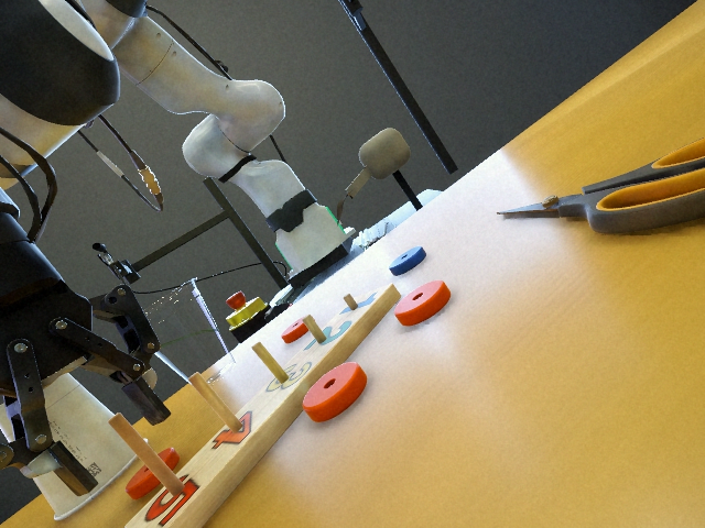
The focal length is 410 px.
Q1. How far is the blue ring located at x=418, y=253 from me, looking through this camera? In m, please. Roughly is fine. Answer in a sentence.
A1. Its depth is about 0.37 m.

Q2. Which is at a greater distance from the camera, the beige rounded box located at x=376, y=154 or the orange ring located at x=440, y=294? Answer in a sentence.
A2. That's the beige rounded box.

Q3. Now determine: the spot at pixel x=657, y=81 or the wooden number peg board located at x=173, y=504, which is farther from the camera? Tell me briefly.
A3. The spot at pixel x=657, y=81, by depth.

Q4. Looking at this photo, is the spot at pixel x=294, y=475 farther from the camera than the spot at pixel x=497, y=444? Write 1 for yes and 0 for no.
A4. 1

